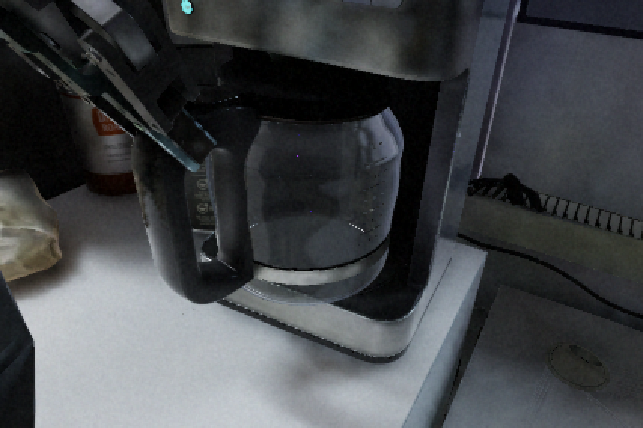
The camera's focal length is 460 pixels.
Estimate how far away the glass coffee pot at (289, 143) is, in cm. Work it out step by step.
Physical span: about 16.9 cm
Edge pixels: (134, 177), (398, 181)
Span in the image = sqrt((398 - 134)^2 + (181 - 177)^2) = 264 px
Depth = focal length * physical span / span in the image = 460 * 16.9 / 264 = 29.4 cm
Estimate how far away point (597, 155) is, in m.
0.565
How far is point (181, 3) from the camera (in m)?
0.283
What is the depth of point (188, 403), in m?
0.335
